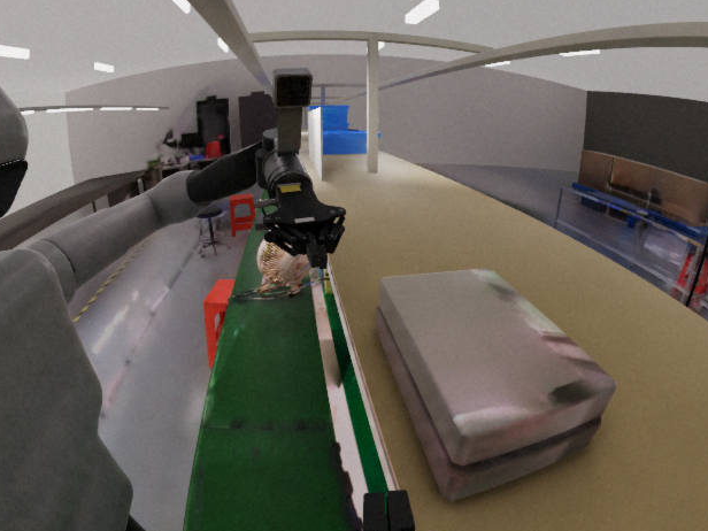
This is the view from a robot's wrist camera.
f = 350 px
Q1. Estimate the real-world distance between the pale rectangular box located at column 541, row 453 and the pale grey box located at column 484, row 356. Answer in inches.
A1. About 2.9 in.

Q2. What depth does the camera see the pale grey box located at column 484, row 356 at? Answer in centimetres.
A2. About 21.3 cm.

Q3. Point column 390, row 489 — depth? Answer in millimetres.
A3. About 199 mm.

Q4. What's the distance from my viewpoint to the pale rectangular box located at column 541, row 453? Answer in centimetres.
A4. About 17.2 cm.

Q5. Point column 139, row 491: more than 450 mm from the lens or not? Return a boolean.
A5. True

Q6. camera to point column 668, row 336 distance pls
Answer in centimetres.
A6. About 29.6 cm.

